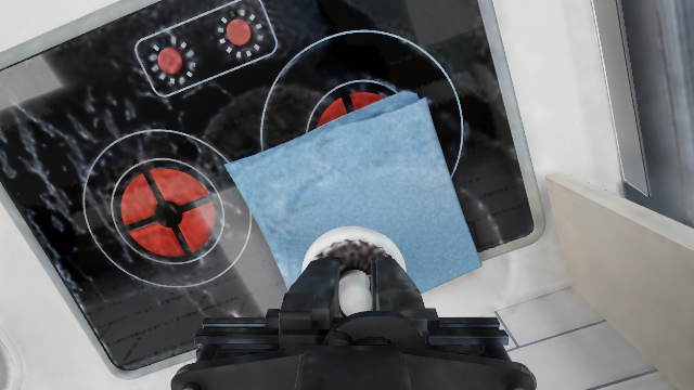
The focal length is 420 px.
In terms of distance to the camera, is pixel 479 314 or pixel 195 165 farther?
pixel 479 314

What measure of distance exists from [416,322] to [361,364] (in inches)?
1.03

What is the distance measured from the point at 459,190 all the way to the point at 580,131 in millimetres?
72

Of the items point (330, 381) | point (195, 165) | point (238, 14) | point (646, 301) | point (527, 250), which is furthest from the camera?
point (527, 250)

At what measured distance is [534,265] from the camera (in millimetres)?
248

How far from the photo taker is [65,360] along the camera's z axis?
263 millimetres

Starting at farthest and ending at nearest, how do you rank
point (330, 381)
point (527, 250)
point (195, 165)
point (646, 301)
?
point (527, 250), point (195, 165), point (646, 301), point (330, 381)

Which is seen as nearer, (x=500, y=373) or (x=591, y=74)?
(x=500, y=373)

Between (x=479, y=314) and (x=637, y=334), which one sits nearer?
(x=637, y=334)

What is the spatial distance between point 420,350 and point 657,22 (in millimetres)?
295

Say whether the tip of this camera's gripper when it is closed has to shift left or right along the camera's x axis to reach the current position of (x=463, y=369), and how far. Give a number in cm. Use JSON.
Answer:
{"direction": "right", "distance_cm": 2.9}

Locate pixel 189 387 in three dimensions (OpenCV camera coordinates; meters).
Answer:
(-0.043, 0.053, 0.115)

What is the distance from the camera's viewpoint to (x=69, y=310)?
253 millimetres

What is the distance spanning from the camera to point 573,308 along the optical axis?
0.234 metres

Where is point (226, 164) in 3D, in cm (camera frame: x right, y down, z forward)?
(-6.3, -1.6, 21.8)

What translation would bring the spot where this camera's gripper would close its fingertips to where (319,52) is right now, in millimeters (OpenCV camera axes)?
(-17, -107, 29)

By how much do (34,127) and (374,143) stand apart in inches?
7.01

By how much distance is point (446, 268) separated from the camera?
0.234m

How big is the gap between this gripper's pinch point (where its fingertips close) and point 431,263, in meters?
0.069

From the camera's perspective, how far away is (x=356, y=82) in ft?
0.700

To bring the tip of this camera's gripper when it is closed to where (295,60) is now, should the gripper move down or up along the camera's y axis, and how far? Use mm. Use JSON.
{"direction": "up", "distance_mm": 103}

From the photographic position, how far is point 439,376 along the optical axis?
0.117m

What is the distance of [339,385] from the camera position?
102 millimetres

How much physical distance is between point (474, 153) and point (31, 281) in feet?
0.875

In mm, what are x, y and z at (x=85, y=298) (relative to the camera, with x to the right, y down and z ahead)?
(-155, 61, 246)

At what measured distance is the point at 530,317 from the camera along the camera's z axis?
0.784 ft

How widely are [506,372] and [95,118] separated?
8.70 inches
